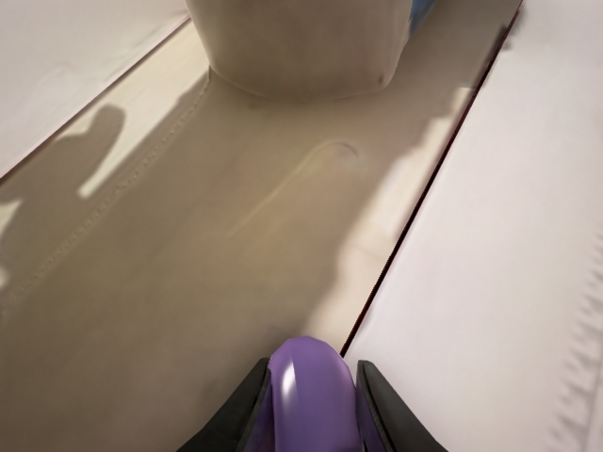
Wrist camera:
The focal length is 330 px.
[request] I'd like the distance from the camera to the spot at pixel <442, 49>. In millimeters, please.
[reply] Estimated at 178 mm.
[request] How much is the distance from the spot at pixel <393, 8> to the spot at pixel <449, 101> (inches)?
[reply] ~2.0 in
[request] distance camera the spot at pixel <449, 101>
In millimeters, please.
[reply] Estimated at 160 mm.
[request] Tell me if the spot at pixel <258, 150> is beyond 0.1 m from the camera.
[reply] Yep.
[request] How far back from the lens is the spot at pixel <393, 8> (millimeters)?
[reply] It's 138 mm away.
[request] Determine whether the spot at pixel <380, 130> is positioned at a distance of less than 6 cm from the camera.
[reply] Nope.
